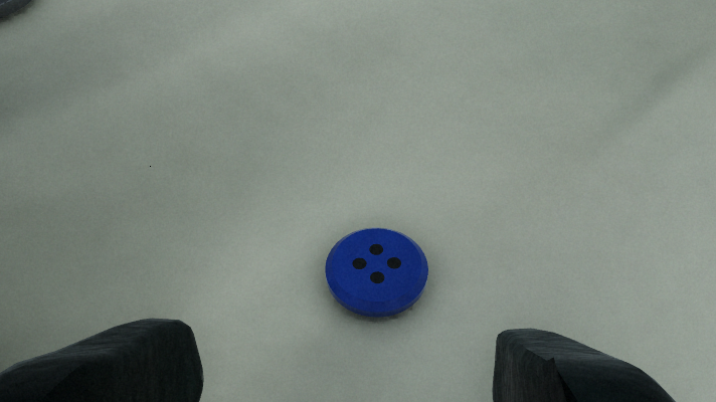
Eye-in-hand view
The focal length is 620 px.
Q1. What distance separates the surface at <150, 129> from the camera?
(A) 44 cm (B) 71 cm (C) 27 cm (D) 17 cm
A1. (D) 17 cm

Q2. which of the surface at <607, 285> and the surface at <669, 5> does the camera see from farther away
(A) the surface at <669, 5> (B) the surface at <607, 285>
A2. (A) the surface at <669, 5>

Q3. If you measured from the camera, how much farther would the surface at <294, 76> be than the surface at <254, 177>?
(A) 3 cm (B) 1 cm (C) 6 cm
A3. (A) 3 cm

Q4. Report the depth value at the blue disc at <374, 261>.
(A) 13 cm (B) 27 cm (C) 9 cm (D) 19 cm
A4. (A) 13 cm

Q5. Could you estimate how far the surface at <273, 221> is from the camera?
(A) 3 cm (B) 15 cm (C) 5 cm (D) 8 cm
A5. (B) 15 cm

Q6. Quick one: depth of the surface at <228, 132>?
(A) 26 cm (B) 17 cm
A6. (B) 17 cm

